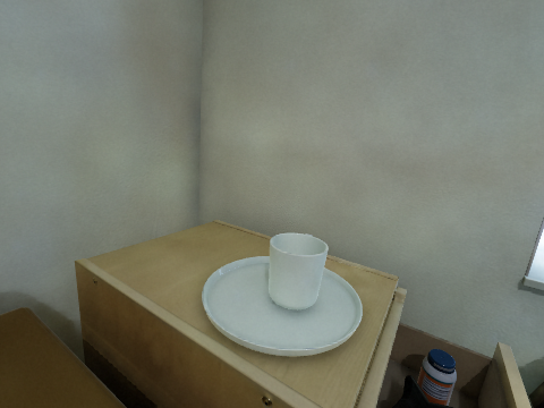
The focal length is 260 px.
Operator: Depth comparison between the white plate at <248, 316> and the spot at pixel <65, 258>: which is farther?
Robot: spot at pixel <65, 258>
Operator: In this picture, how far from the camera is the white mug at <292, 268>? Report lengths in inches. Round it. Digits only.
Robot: 15
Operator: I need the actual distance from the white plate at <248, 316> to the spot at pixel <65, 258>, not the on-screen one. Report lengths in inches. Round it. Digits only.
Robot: 23
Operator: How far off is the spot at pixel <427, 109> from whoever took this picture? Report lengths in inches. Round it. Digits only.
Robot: 23
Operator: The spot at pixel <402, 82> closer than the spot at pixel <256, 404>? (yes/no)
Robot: No.
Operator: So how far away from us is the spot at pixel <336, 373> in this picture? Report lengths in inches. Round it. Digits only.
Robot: 13
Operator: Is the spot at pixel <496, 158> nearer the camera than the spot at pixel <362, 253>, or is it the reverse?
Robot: spot at pixel <496, 158>
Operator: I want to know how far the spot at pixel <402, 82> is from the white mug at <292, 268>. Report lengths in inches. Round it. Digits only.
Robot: 20
